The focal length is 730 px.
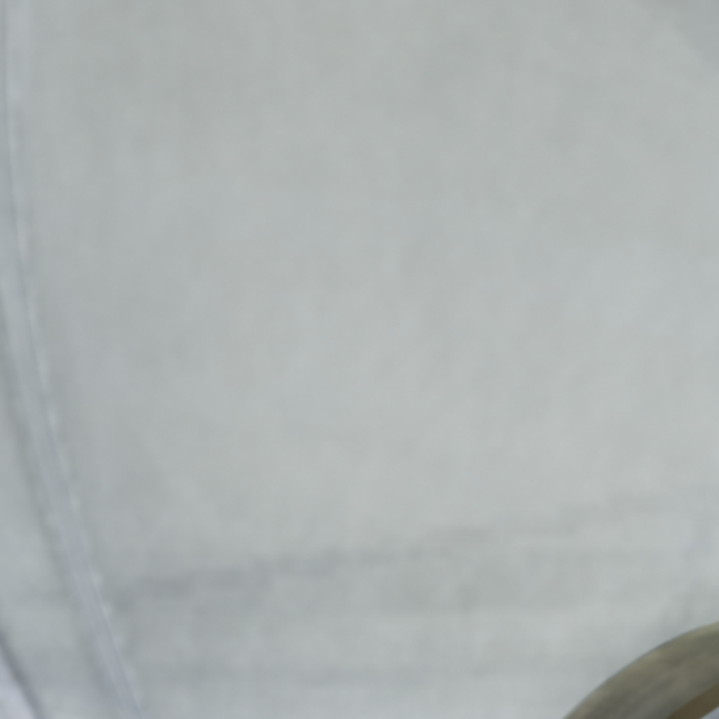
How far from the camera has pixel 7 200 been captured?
8.9 centimetres

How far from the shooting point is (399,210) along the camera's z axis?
3.36 inches

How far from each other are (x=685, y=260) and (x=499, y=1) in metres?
0.039

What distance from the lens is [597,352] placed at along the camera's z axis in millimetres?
91

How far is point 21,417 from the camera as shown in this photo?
0.107 meters

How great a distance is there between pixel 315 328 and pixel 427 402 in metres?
0.018

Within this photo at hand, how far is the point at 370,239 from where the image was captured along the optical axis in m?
0.087

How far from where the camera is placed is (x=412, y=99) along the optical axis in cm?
8.0

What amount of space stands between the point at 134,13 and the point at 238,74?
0.015m

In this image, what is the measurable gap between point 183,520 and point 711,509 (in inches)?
3.21

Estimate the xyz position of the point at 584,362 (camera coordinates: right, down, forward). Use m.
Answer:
(0.029, 0.000, 0.092)

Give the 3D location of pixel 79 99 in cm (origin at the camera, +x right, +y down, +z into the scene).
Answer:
(-3.5, -3.2, 8.2)

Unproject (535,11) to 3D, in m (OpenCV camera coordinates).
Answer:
(0.018, -0.040, 0.074)

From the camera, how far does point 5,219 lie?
0.091 m

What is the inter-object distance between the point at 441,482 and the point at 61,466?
0.058 metres

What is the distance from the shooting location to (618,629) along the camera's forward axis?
4.41 inches

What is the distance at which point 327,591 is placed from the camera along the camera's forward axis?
0.111 m
